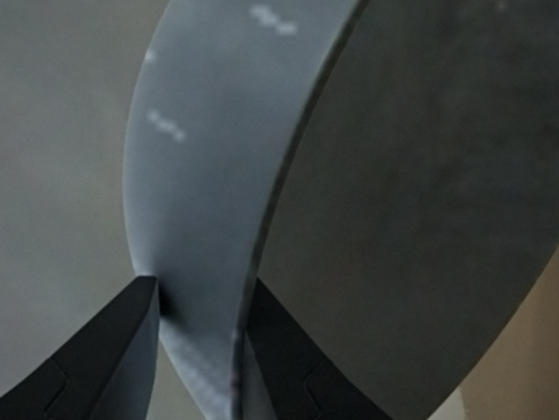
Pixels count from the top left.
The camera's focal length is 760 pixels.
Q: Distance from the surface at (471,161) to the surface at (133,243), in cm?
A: approximately 14.3 centimeters
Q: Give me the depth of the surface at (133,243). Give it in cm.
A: approximately 15.7 centimeters
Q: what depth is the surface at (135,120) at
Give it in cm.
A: approximately 15.2 centimeters
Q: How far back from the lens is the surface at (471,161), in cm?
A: approximately 26.1 centimeters
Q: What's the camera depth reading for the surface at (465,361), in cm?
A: approximately 24.3 centimeters
